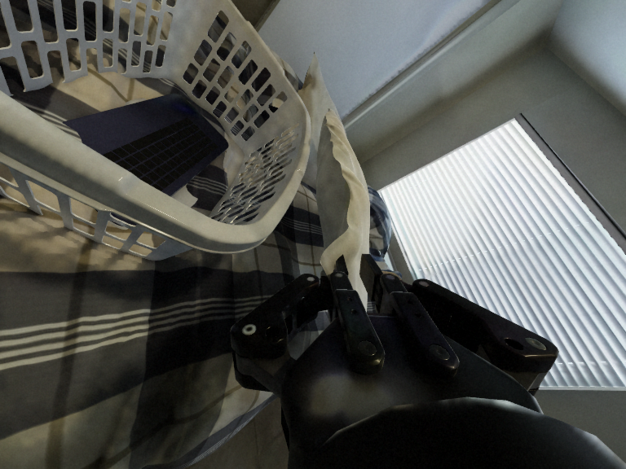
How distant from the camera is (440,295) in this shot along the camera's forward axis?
106mm

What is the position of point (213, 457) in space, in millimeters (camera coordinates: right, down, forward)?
(-414, 925, 805)

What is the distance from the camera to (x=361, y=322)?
0.079 metres

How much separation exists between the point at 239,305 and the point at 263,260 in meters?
0.134

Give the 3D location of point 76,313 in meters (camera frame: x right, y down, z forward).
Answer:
(-0.288, 0.097, 0.236)

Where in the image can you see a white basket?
(22, 139)

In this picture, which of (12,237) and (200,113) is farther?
(200,113)

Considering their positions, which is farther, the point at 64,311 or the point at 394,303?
the point at 64,311

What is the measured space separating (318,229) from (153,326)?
621 millimetres

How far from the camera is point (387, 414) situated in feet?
0.124

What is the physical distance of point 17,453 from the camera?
0.181 metres

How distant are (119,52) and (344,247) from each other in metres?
0.680

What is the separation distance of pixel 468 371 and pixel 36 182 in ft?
1.133

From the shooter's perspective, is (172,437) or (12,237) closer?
(12,237)

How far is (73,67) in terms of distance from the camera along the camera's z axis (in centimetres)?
34.4

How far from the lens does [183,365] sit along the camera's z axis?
0.292m

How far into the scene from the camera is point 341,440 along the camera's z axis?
3.7 centimetres

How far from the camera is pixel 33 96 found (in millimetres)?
292
